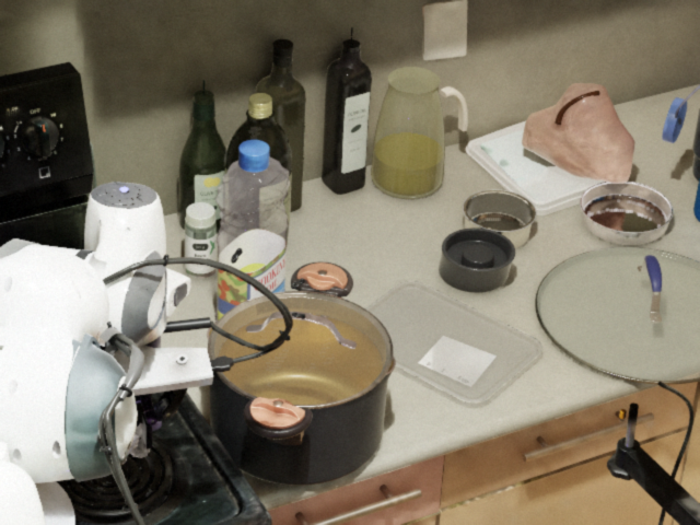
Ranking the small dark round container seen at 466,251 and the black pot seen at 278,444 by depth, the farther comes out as the small dark round container.
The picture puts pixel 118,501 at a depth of 2.24 m.
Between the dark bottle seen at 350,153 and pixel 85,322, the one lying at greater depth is the dark bottle seen at 350,153.
